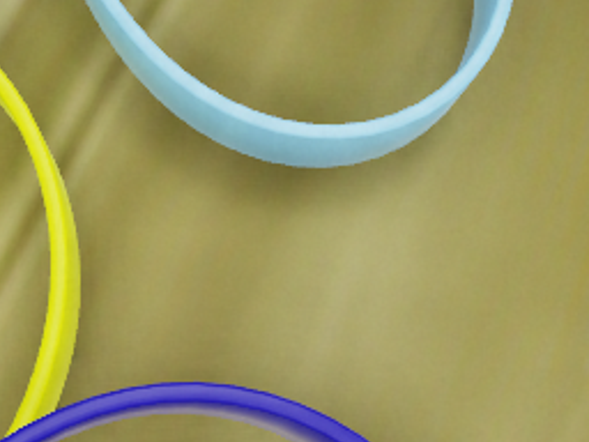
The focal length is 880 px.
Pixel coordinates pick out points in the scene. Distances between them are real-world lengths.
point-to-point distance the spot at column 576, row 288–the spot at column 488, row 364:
1.5 cm.
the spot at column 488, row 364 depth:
10.8 cm.
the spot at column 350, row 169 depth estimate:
11.2 cm.
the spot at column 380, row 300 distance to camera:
10.9 cm.
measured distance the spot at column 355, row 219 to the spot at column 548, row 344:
2.7 cm.
